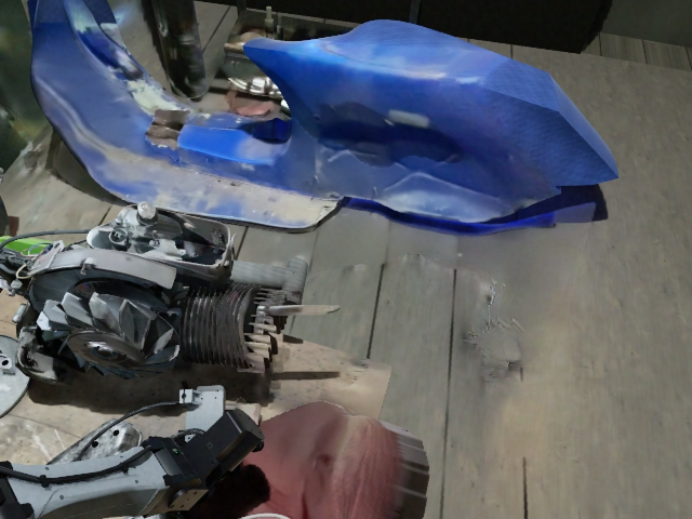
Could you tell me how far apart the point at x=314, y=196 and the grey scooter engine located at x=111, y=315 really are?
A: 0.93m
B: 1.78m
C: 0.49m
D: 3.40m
A

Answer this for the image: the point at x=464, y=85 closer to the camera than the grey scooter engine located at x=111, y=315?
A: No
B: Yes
A

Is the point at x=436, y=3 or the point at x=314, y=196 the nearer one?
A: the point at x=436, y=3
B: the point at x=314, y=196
B

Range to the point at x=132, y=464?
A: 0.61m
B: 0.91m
A

